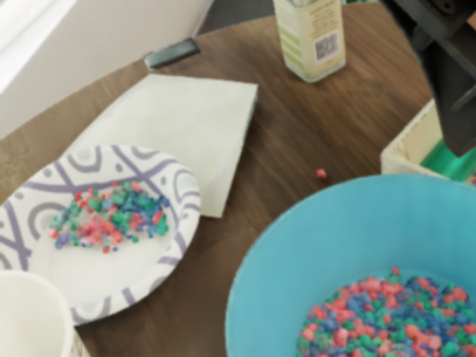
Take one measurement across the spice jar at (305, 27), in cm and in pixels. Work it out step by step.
True size ≈ 5.3 cm
Endpoints: (279, 31), (342, 23)
Apparent size = √((342 − 279)² + (31 − 23)²) = 64 px
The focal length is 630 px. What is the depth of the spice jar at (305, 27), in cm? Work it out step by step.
Distance from the camera = focal length × true size / apparent size = 630 × 5.3 / 64 = 52.2 cm
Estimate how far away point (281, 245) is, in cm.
36.2
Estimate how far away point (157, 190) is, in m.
0.46
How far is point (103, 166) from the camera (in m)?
0.47
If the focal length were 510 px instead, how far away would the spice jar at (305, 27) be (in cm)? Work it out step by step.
Distance from the camera = focal length × true size / apparent size = 510 × 5.3 / 64 = 42.2 cm
